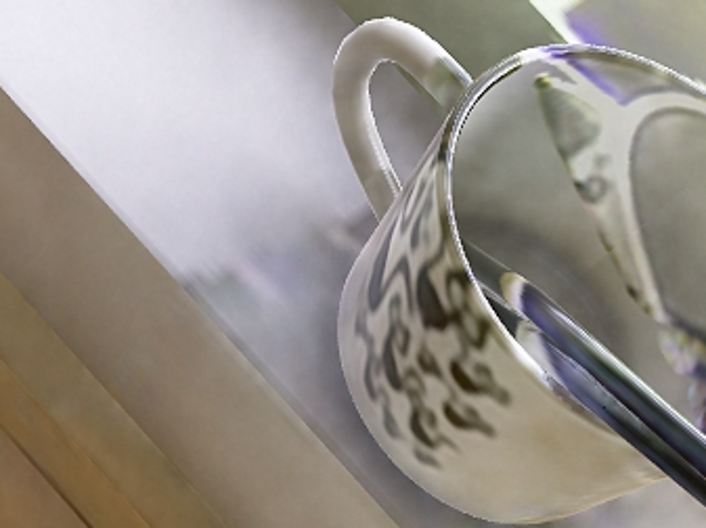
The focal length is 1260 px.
The chopstick near column 537, row 344 vs point column 342, row 355, which is nearer the lens?
The chopstick near column 537, row 344
Work out how far point column 478, row 147 is from the camera's viewpoint.
31.7 cm
Which is nearer to us in this shot, point column 417, row 378 or point column 698, row 447?
Point column 698, row 447
Is point column 629, row 487 more than 10 cm from where the picture was taken? Yes or no?
Yes
checking depth order, point column 455, row 327 or point column 616, row 210 nearer the camera?
Point column 455, row 327
Point column 417, row 378 and point column 698, row 447: distance?
8.1 cm
How far do you reckon the chopstick near column 537, row 344 is from point column 342, row 355?
8.6 cm
need distance point column 478, row 147 to point column 616, row 210
4.6 cm
